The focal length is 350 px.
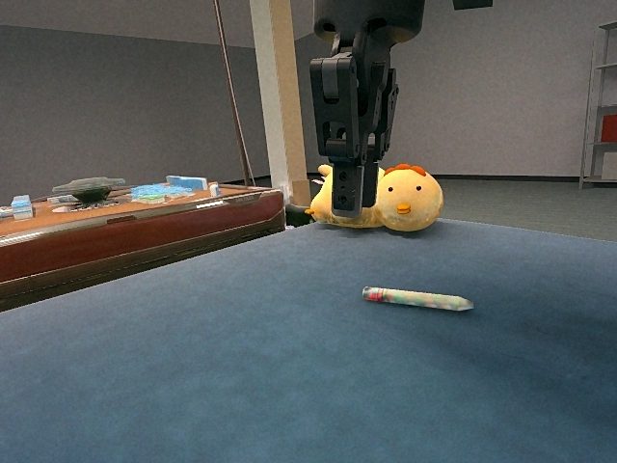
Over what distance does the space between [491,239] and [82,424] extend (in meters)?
0.461

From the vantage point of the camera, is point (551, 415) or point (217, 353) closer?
point (551, 415)

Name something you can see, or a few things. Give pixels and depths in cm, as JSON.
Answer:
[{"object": "stick", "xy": [387, 294], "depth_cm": 31.4}]

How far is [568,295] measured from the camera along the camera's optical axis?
11.86 inches

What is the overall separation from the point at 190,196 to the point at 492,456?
46.94 inches

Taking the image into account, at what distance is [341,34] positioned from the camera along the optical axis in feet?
0.721

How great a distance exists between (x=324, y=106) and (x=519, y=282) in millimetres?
256

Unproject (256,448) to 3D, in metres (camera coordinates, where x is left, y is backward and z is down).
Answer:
(0.026, -0.181, 0.110)

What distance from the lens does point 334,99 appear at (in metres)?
0.218

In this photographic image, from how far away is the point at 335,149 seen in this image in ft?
0.743

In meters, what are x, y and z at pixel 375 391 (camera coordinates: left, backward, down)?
(-0.040, -0.212, 0.095)

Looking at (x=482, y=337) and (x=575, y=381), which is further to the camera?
(x=482, y=337)

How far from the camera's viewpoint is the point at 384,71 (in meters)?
0.233

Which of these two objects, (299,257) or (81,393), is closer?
(81,393)

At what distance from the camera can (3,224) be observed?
1014 mm

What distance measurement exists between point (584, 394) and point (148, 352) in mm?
289

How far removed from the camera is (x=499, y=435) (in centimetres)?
17.4

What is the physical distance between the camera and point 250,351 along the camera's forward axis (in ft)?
0.871
